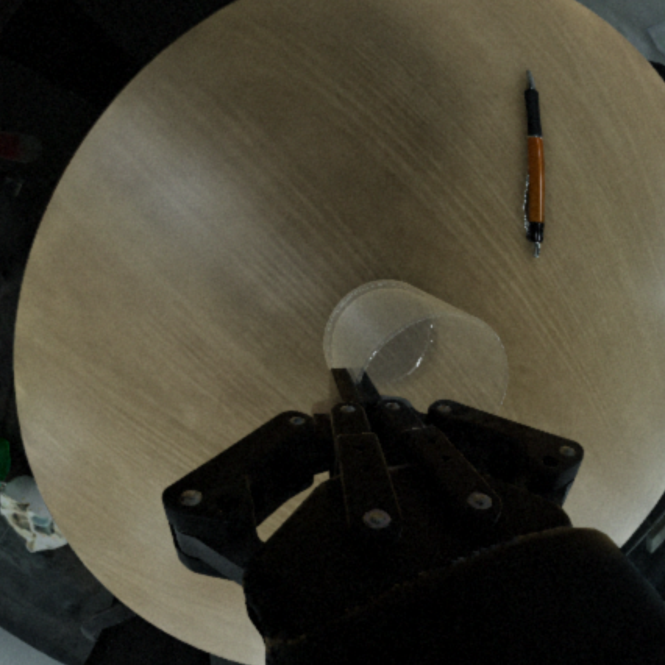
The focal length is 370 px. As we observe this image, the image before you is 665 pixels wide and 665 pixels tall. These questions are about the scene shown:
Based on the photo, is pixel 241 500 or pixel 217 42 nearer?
pixel 241 500

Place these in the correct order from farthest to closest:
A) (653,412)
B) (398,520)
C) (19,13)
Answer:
(653,412) → (19,13) → (398,520)

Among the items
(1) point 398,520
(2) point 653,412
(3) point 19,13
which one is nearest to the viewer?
(1) point 398,520

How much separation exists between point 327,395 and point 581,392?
0.827ft

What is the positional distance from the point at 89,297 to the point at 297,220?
148 millimetres

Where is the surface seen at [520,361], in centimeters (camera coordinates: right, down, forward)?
(15.4, 2.5, 27.8)

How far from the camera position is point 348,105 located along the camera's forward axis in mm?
201

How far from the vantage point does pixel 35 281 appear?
7.79 inches

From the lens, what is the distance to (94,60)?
0.266 metres

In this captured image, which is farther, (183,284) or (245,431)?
(245,431)

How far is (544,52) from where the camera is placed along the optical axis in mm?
205

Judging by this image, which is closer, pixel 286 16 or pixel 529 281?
pixel 286 16

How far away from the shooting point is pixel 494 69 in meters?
0.205

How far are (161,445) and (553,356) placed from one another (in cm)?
32.6

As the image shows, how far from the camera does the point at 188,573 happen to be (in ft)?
0.982

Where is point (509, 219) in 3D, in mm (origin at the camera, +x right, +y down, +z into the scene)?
(130, -79, 240)

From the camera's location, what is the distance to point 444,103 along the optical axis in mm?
209

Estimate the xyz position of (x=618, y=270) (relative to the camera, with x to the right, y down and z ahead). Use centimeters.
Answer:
(26.9, -5.1, 27.3)

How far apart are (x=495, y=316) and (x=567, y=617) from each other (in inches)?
9.99

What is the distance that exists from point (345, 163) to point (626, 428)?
43.3 centimetres

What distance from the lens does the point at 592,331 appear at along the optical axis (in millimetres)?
285

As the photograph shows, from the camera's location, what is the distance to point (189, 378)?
237 millimetres

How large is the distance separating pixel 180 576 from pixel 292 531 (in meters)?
0.334
